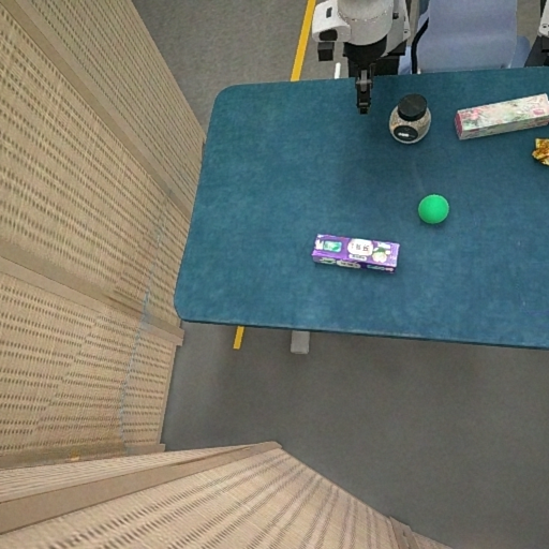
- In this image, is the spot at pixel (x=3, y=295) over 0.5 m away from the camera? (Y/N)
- Y
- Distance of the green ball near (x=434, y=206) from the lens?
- Roughly 0.91 m
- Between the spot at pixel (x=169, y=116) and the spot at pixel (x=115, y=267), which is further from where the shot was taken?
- The spot at pixel (x=169, y=116)
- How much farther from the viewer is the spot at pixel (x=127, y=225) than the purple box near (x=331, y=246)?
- Roughly 0.43 m
